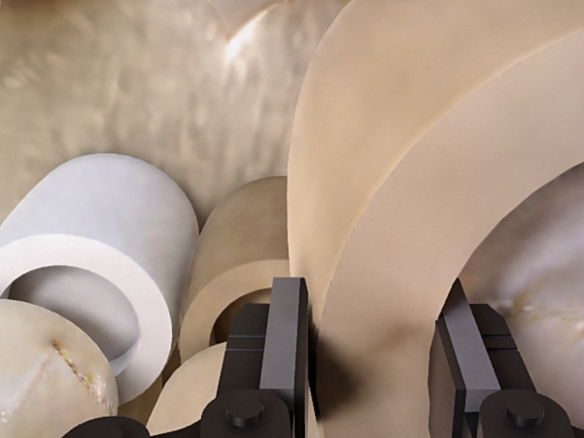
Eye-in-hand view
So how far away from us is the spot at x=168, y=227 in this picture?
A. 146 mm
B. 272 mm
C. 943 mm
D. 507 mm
D
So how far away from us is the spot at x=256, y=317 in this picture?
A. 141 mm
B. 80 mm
A
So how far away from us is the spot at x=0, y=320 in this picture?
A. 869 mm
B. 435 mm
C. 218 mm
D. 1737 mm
B
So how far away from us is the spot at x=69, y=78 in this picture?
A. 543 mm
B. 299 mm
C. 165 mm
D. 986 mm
A
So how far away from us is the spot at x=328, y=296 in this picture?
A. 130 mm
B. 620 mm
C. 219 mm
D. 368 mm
A
